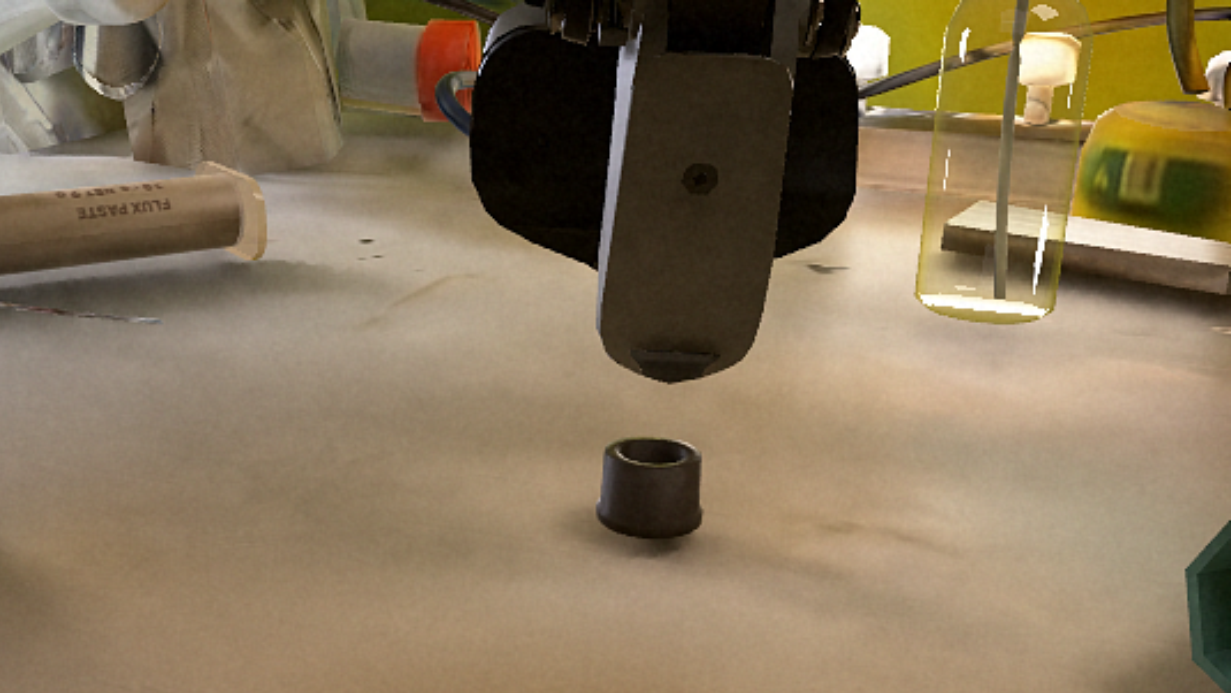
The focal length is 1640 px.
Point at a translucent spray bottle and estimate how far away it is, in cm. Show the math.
Location: (1034, 67)
Endpoints: (931, 150), (1074, 167)
Size in the image = √((1074 - 931)² + (167 - 150)²) = 144 px
Actual size ≈ 3.0 cm
Depth = focal length · actual size / size in the image = 1640 · 3.0 / 144 = 34.2 cm
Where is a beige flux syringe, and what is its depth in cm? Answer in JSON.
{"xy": [58, 238], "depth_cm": 38.1}
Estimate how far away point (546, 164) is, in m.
0.253
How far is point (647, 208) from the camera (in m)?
0.201
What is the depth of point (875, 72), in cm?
53.2
